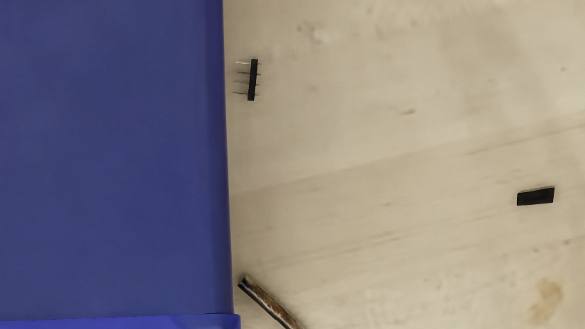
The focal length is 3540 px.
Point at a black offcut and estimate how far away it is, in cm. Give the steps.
Pixel: (532, 199)
Endpoints: (517, 198), (553, 195)
Size in pixels = √((553 - 517)² + (198 - 195)²) = 36 px
Physical size ≈ 1.4 cm
Depth = focal length · physical size / size in pixels = 3540 · 1.4 / 36 = 137.7 cm
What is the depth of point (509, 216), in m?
1.34
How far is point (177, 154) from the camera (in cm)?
119.4
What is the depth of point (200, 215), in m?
1.19
